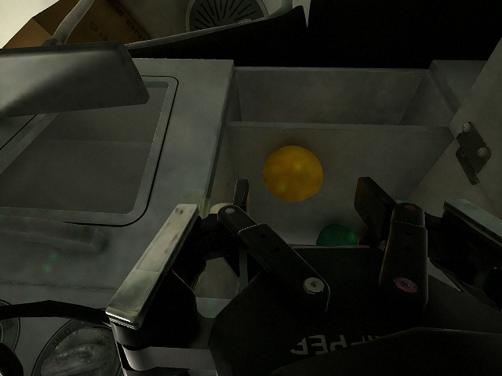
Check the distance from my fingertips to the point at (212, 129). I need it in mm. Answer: 128
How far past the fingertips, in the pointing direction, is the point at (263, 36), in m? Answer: 0.265
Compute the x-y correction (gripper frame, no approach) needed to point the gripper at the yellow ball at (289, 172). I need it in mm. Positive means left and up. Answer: (-5, -28)
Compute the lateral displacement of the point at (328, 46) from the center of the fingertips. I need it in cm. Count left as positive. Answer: -7.5
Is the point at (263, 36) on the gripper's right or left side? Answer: left
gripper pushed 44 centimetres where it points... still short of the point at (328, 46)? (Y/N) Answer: N
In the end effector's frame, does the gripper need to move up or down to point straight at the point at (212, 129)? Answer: up
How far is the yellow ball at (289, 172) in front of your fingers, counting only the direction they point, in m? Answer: 0.091
